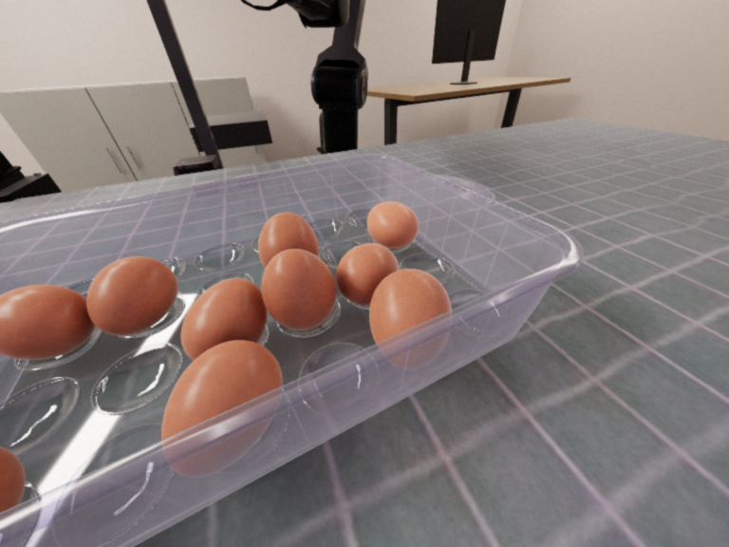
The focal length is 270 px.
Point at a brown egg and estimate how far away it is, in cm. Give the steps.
Position in the image: (122, 284)
Endpoints: (120, 259), (143, 330)
Apparent size = sqrt((143 - 120)**2 + (330 - 259)**2) = 75 px
Real size ~ 4.6 cm
Distance from the camera = focal length * real size / apparent size = 270 * 4.6 / 75 = 16.6 cm
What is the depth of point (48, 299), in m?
0.148
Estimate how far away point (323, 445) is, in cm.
12.6
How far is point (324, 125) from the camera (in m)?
0.542
